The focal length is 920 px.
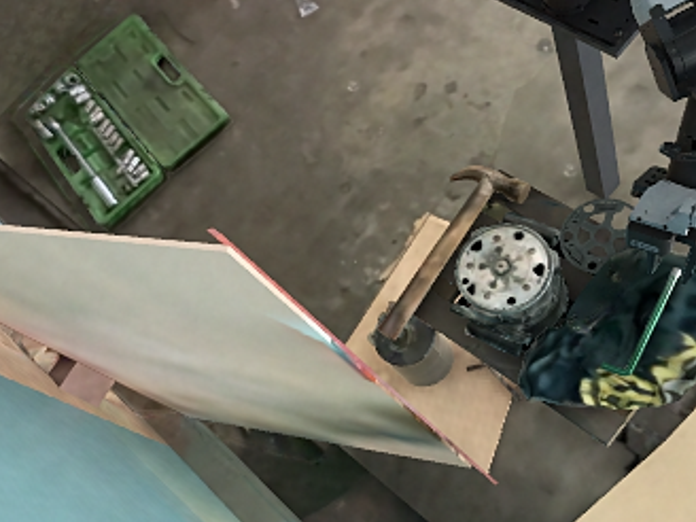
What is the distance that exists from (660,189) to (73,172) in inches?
64.65

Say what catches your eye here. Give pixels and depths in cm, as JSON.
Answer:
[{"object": "green socket case", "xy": [94, 134], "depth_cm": 222.6}]

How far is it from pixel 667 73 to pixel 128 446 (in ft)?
3.447

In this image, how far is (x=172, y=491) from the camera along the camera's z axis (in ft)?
4.945

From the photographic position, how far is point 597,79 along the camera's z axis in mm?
1460

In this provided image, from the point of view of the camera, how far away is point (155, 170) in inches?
83.38

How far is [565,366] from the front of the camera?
1.070 metres

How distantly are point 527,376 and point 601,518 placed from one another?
0.607 m

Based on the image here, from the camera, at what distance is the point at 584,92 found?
1459mm

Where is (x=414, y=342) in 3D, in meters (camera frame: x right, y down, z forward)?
(0.114, 0.144, 1.641)

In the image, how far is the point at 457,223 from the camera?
1.205 metres

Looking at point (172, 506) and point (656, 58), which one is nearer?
point (656, 58)

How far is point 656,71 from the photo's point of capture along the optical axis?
90.3cm

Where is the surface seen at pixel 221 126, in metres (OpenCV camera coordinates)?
(-0.293, -0.311, 2.132)

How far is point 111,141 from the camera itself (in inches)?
86.24

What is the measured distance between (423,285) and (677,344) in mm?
300
